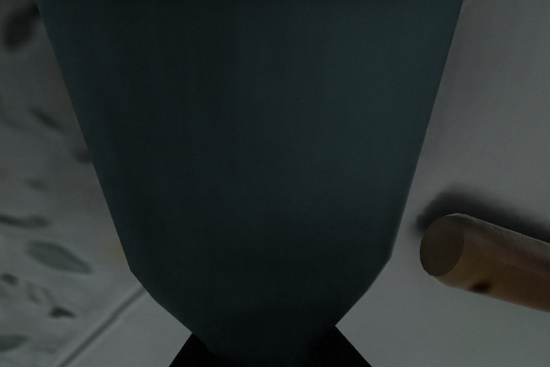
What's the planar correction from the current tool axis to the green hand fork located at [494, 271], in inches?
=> Right by 2.6 in and down by 0.5 in.
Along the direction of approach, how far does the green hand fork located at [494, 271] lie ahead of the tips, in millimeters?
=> Approximately 32 mm.
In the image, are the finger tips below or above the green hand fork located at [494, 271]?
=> Below.
